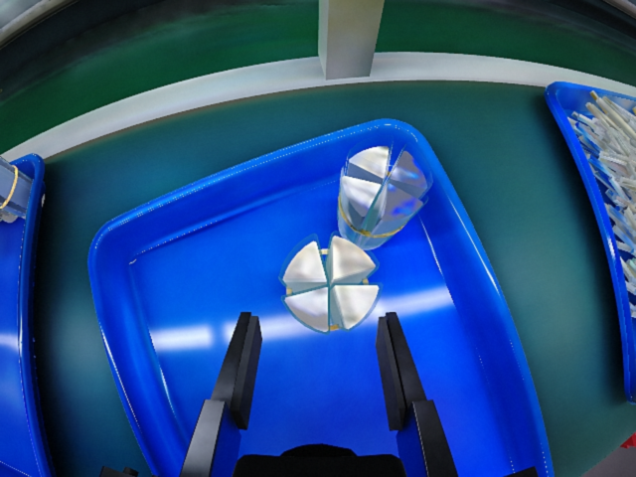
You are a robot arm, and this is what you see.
Query: I want to know how far pixel (442, 245) is from the camera. (Unit: inches) Tell me briefly.
Result: Estimated at 7.9 inches.
Query: What is the depth value of pixel (330, 433) (inches)? Tell me briefly.
Result: Around 6.9 inches.
Query: Which is at a greater distance from the camera, pixel (402, 39) or pixel (377, 104)? Tell me briefly.
Result: It's pixel (402, 39).
Query: How far is pixel (188, 92) away from pixel (377, 104) (inches)? Tell me briefly.
Result: roughly 6.6 inches
Query: For this image, is pixel (543, 381) less than 15 inches away from the camera? Write 1 for yes and 0 for no.
Result: 1
Query: What's the z-distance of pixel (188, 92) from the camera (inches)? Tell me briefly.
Result: Depth: 9.7 inches.
Query: distance camera pixel (464, 347)
(Unit: inches) Tell me briefly.
Result: Estimated at 7.5 inches.
Query: Length of the straight line joining pixel (442, 245) and pixel (543, 381) (inches)? Tell me briefly.
Result: 5.6 inches
